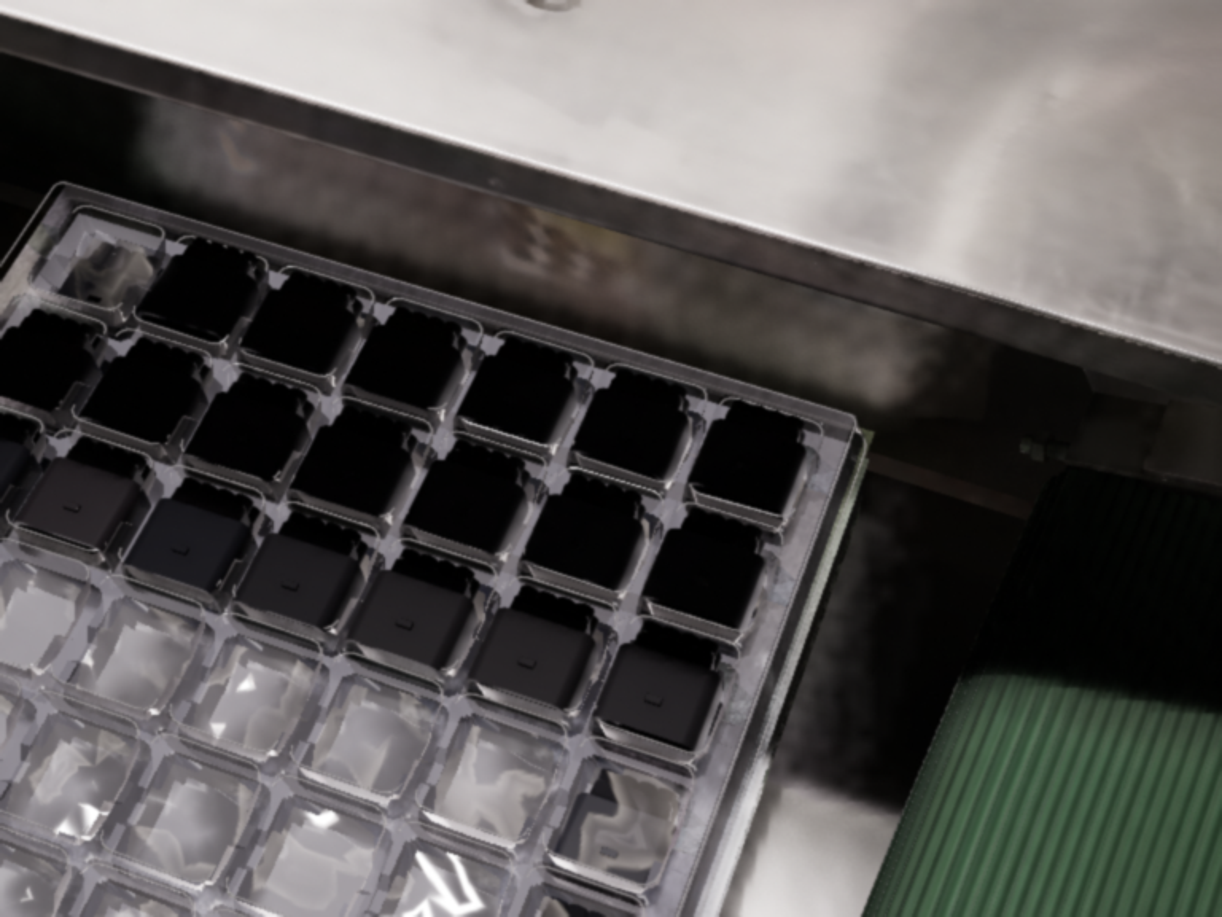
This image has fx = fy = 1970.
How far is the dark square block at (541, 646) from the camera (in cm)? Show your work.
Real size ≈ 5.3 cm
Endpoints: (488, 629), (596, 665)
Size in pixels = √((596 − 488)² + (665 − 629)²) = 114 px
Depth = focal length × real size ÷ size in pixels = 1970 × 5.3 ÷ 114 = 91.6 cm
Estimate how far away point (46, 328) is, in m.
0.997
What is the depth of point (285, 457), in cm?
95.8
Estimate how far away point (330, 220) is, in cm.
106.8
